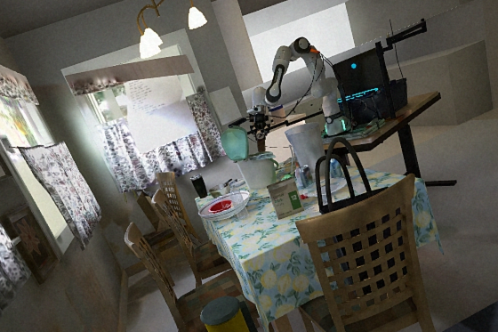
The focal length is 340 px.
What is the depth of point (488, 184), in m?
2.774
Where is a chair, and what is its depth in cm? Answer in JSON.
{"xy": [374, 319], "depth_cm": 128.8}
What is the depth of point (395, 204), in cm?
110.6
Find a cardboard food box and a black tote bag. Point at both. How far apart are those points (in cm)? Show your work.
Cardboard food box: at (288, 203), depth ~ 163.8 cm
Black tote bag: at (353, 200), depth ~ 138.0 cm
Difference in the image plane ~ 21.7 cm
Depth difference = 163.8 - 138.0 = 25.8 cm
Straight-line distance = sqrt(difference in the image plane**2 + depth difference**2) = sqrt(21.7**2 + 25.8**2) = 33.7 cm
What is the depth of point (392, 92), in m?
2.569
